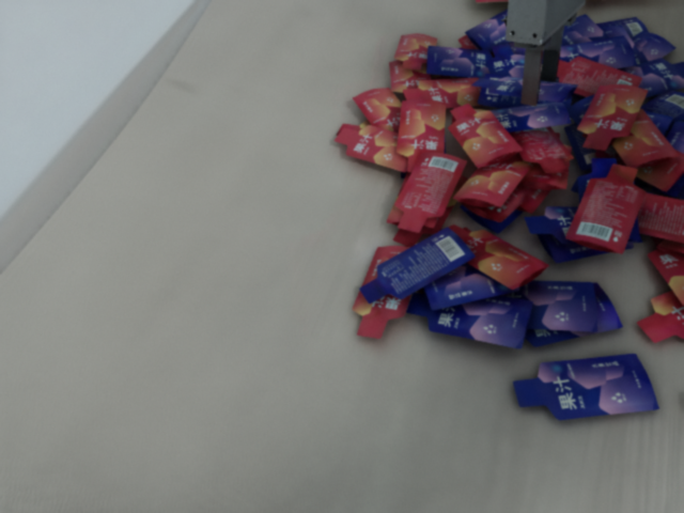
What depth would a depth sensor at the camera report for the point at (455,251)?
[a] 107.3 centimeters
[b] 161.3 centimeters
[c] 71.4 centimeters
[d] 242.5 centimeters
c
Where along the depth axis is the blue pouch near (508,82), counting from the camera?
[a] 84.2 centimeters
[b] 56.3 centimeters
a
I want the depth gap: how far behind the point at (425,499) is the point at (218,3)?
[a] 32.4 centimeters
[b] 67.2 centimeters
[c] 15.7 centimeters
b
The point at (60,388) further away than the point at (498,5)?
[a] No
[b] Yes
a
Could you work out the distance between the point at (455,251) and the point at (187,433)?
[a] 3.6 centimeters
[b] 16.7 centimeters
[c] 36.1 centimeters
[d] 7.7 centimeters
c
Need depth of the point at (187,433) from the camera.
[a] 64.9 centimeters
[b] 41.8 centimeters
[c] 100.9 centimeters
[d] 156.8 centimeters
a
